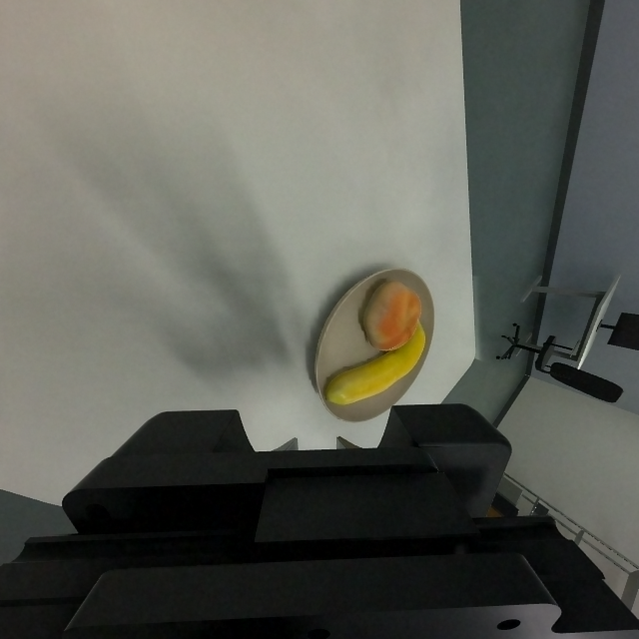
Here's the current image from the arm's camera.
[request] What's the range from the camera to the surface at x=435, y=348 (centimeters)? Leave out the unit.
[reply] 40.6
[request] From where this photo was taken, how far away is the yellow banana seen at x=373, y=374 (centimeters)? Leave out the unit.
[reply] 26.1
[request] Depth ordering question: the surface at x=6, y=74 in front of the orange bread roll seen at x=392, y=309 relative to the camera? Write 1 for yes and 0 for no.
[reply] 1
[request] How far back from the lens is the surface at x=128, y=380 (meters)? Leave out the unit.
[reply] 0.155
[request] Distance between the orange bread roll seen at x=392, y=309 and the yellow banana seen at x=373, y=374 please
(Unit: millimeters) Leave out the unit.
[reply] 94
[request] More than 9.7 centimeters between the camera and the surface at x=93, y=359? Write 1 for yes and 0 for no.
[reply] 1
